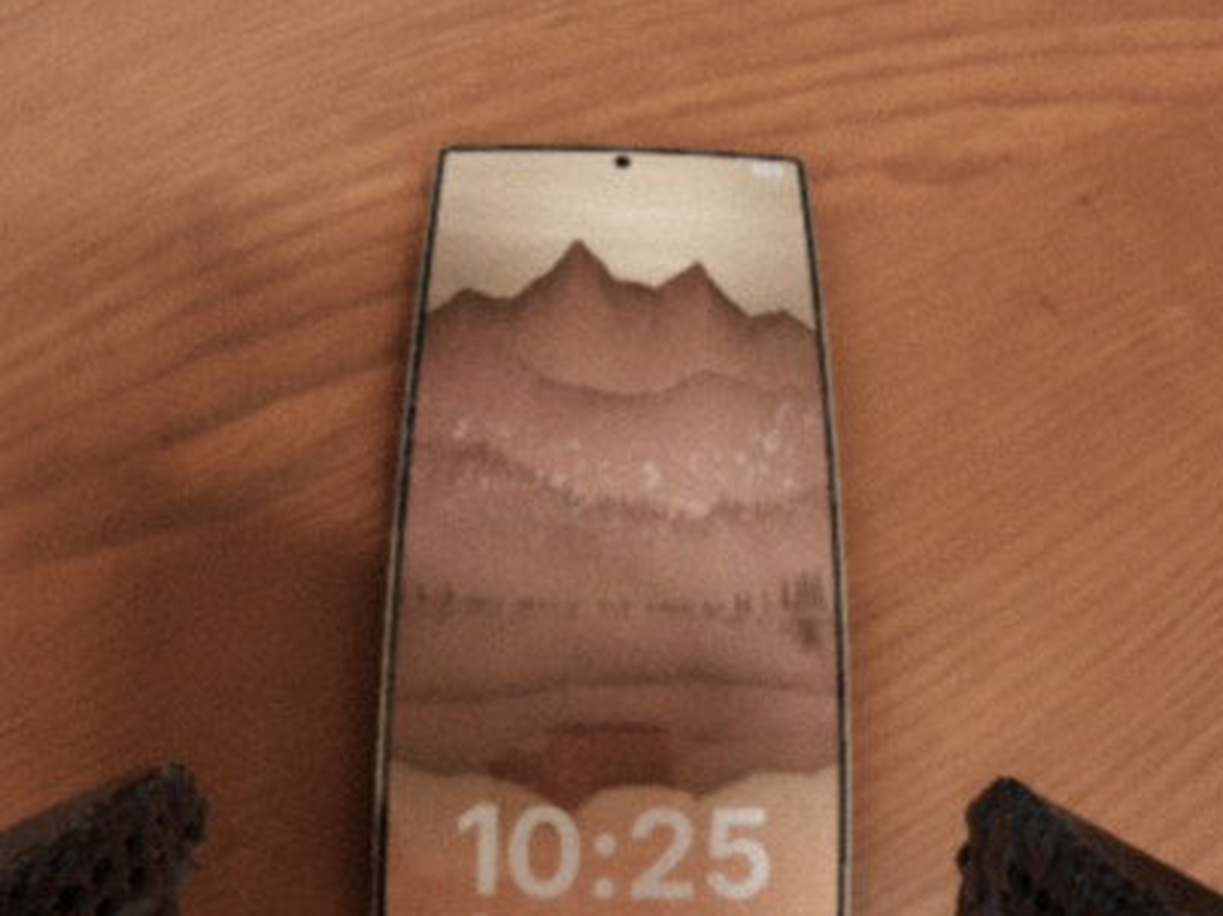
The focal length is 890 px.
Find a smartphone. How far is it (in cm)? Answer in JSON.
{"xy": [578, 787], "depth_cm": 14.0}
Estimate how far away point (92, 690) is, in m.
0.152
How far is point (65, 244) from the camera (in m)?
0.183
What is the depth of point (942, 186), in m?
0.188
